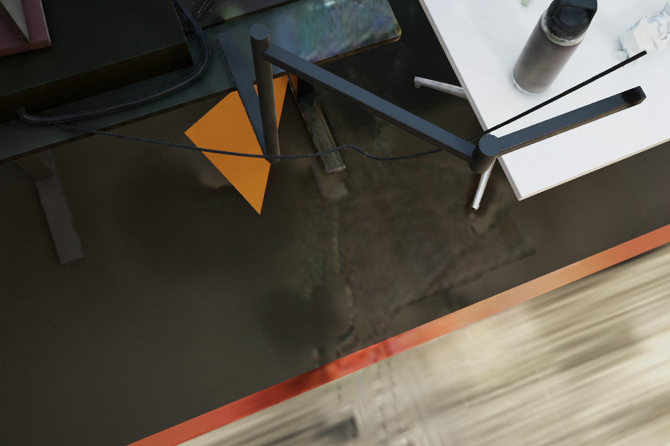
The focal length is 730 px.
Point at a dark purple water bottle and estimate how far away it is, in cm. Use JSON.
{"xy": [526, 71], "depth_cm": 138.7}
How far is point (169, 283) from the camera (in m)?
1.995
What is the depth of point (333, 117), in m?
2.183
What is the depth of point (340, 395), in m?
1.962
